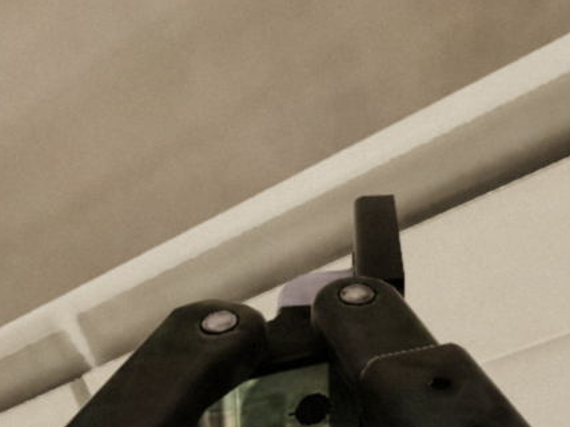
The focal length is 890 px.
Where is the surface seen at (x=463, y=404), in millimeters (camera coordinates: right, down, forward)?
(18, 20, 91)

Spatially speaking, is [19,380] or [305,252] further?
[19,380]

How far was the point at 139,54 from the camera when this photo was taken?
2.577ft

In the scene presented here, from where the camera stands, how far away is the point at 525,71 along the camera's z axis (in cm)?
33.1

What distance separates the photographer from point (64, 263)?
2.859ft

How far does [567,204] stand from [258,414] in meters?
0.22

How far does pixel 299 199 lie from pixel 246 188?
0.37 m

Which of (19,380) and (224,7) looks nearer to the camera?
(19,380)

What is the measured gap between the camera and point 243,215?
40.3 cm

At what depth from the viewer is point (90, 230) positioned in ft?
2.78

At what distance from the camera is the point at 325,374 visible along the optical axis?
12.1 centimetres

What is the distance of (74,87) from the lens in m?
0.83

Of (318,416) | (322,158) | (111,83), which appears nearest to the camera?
(318,416)

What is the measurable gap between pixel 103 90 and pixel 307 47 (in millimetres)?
211

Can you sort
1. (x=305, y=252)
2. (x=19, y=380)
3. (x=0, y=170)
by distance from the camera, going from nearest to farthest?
1. (x=305, y=252)
2. (x=19, y=380)
3. (x=0, y=170)

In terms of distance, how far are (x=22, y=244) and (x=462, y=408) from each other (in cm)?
85.0

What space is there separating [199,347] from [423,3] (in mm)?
579

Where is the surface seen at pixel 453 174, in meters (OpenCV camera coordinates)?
(0.067, -0.016, 0.352)

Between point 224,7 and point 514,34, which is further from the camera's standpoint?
point 224,7

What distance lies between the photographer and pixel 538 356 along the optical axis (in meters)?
0.34

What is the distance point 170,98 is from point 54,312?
0.34 metres

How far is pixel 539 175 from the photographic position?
0.32 metres

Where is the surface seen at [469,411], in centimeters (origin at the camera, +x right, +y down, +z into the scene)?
(1.9, 2.0, 9.0)
